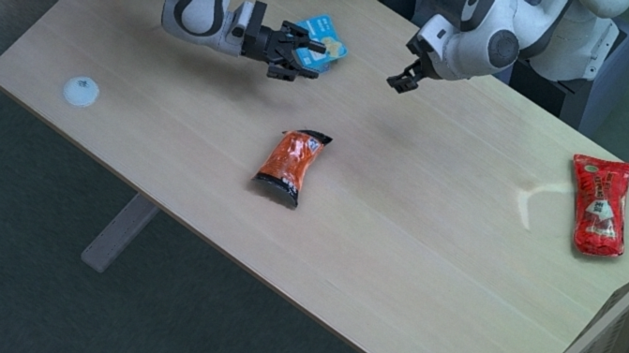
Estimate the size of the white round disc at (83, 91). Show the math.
Actual span ≈ 7.1 cm
Edges: (63, 91), (97, 91)
Apparent span = 97 - 63 = 34 px
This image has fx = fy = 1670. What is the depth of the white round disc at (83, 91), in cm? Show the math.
Depth = focal length * actual span / apparent span = 1670 * 7.1 / 34 = 348.7 cm
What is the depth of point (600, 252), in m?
3.41
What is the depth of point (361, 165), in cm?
352.5
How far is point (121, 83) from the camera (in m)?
3.59
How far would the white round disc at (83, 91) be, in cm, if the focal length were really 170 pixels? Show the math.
Depth = focal length * actual span / apparent span = 170 * 7.1 / 34 = 35.5 cm
